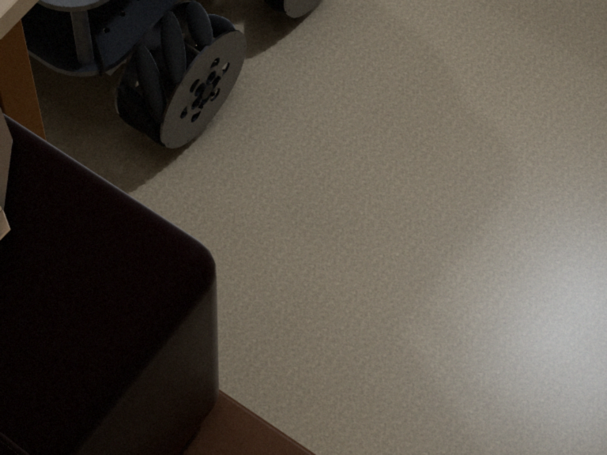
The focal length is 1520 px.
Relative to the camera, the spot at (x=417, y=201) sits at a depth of 2.01 m.
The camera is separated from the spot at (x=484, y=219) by 2.00 m.
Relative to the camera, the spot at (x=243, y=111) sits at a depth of 2.06 m.
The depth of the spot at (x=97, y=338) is 1.10 m.
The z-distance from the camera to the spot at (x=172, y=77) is 1.87 m.
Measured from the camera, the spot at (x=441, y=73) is 2.10 m away.
